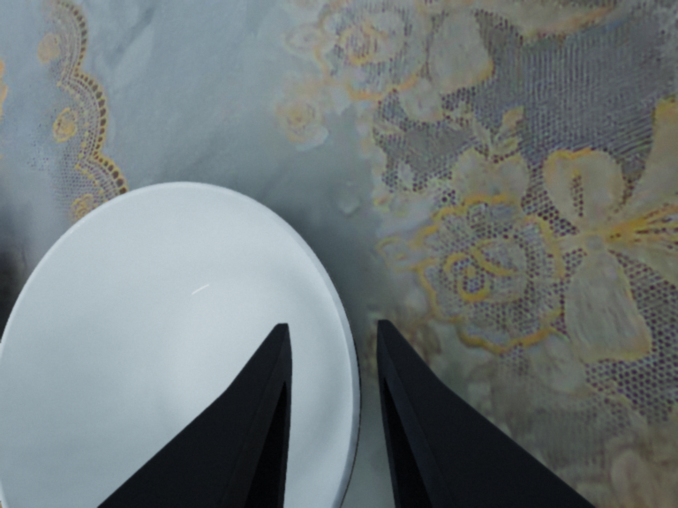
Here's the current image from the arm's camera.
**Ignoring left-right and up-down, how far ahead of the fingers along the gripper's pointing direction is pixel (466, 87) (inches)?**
4.3 in.

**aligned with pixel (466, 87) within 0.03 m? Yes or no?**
No.

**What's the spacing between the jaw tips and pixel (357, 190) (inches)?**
3.6 in.

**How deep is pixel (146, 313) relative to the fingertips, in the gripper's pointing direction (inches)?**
2.3 in.

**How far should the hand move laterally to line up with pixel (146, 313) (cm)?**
8.2 cm to the left.

